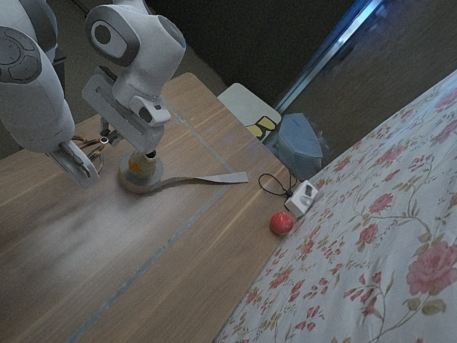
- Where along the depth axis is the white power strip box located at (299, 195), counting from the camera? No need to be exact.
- 112 cm
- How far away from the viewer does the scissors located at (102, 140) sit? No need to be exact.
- 68 cm
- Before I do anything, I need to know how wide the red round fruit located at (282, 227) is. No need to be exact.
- 7 cm
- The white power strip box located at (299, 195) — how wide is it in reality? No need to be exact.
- 8 cm
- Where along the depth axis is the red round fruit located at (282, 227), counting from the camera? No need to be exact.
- 100 cm
